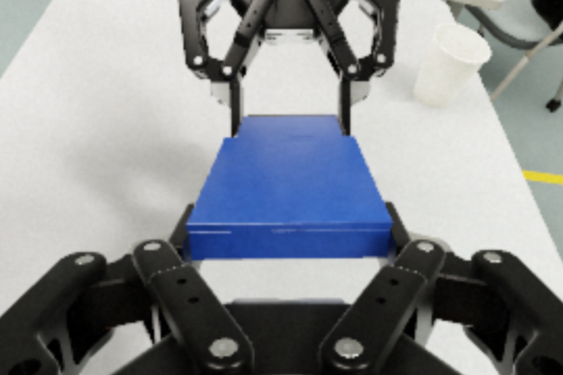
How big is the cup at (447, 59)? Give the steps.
Actual size ≈ 10.7 cm
Edge pixels: (416, 97), (472, 31)
Apparent size = √((472 − 416)² + (97 − 31)²) = 87 px
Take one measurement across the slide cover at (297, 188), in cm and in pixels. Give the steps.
Actual size ≈ 7.0 cm
Edge pixels: (202, 188), (376, 188)
Apparent size = 376 − 202 = 174 px
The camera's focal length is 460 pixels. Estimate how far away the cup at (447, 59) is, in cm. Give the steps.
Depth = focal length × actual size ÷ apparent size = 460 × 10.7 ÷ 87 = 56.6 cm
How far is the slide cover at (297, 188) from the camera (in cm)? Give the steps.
Depth = focal length × actual size ÷ apparent size = 460 × 7.0 ÷ 174 = 18.5 cm
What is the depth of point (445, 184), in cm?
51.5
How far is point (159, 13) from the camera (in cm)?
61.6
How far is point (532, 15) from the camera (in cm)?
156.5
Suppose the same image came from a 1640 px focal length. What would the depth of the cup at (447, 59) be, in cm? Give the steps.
Depth = focal length × actual size ÷ apparent size = 1640 × 10.7 ÷ 87 = 201.7 cm
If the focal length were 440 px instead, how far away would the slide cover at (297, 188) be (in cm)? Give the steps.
Depth = focal length × actual size ÷ apparent size = 440 × 7.0 ÷ 174 = 17.7 cm
